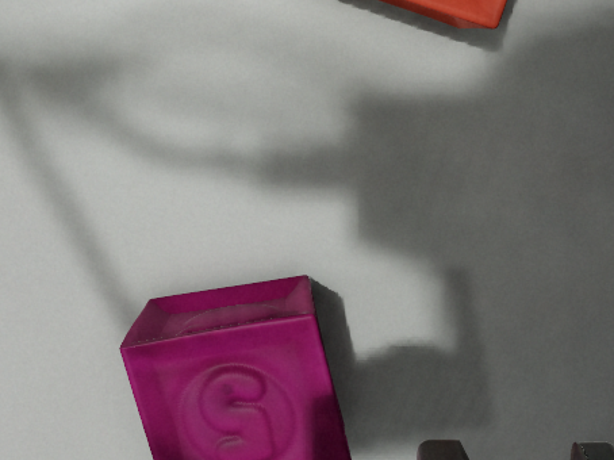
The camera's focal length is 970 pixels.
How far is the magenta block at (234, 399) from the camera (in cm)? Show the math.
Physical span ≈ 5.4 cm
Endpoints: (140, 419), (332, 379)
Span in the image = √((332 − 140)² + (419 − 379)²) = 196 px
Distance from the camera = focal length × physical span ÷ span in the image = 970 × 5.4 ÷ 196 = 26.7 cm
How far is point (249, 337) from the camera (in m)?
0.26
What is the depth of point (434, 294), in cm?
31.1
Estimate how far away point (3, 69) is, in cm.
28.5
